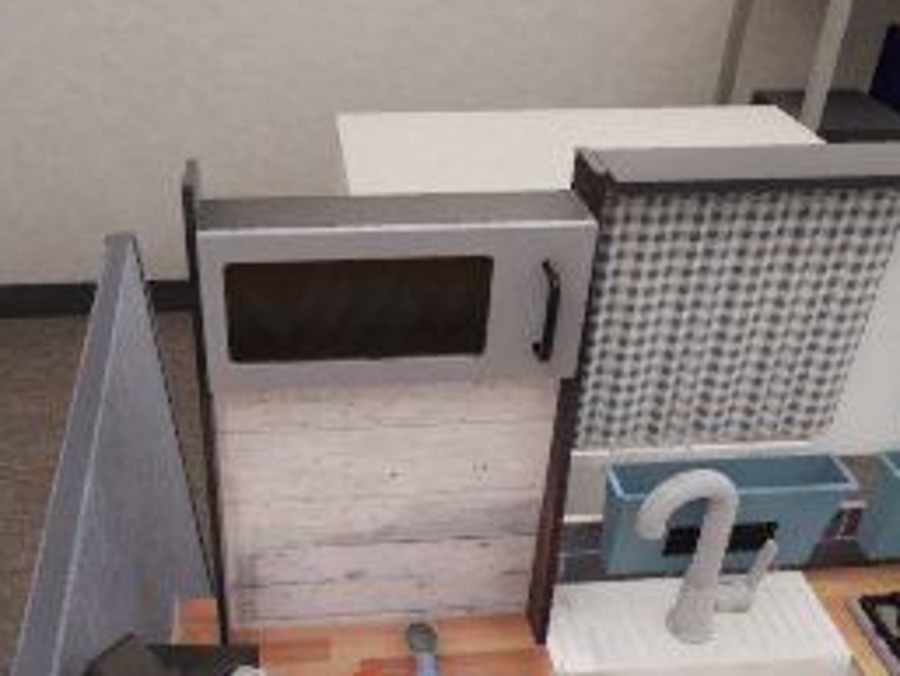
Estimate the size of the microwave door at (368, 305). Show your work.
Actual size ≈ 32.4 cm
Opposite edges: (203, 312), (587, 296)
Apparent size = √((587 − 203)² + (312 − 296)²) = 384 px
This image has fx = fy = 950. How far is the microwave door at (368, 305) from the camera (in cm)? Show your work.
Depth = focal length × actual size / apparent size = 950 × 32.4 / 384 = 80.2 cm
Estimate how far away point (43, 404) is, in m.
2.28
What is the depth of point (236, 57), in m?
2.30
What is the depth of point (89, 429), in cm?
94.1
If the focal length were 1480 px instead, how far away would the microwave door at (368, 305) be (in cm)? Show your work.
Depth = focal length × actual size / apparent size = 1480 × 32.4 / 384 = 124.9 cm
